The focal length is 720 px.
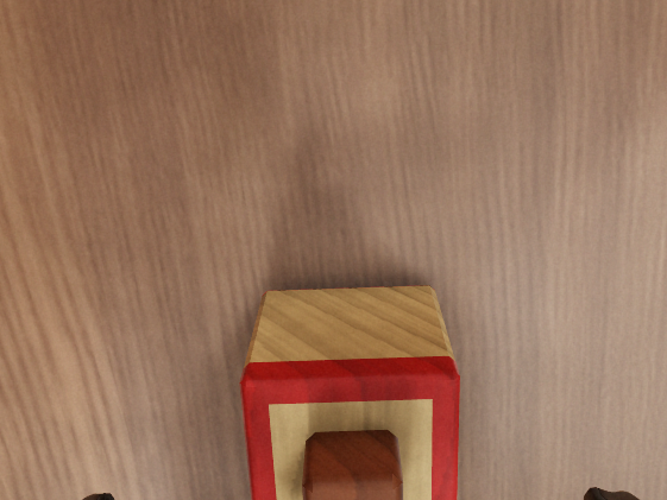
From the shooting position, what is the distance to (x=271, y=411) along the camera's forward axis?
10.3 cm

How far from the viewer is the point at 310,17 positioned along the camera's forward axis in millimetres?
115

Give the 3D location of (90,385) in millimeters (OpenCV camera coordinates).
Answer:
(-47, 26, 140)

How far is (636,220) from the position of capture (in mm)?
126

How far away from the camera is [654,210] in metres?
0.125

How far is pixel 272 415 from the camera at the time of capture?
10.3 centimetres

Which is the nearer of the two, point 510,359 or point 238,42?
point 238,42

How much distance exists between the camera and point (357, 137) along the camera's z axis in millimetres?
122

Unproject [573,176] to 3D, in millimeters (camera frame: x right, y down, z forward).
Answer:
(42, -13, 123)

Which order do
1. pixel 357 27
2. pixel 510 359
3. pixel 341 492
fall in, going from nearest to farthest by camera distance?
1. pixel 341 492
2. pixel 357 27
3. pixel 510 359

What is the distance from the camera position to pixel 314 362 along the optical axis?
105 millimetres

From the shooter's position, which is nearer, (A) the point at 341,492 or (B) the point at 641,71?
(A) the point at 341,492

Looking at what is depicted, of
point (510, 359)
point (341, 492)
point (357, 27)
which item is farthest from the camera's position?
point (510, 359)

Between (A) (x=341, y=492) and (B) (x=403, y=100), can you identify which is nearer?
(A) (x=341, y=492)

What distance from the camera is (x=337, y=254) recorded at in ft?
0.424

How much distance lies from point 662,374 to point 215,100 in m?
0.098

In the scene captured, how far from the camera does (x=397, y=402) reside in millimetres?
102

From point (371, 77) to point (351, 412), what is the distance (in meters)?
0.054

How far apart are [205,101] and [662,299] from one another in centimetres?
9.0

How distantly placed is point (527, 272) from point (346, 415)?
1.86 inches

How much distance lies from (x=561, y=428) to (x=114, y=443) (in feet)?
0.293

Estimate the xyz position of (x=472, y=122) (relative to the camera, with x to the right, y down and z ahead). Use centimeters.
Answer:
(2.4, -2.2, 12.0)
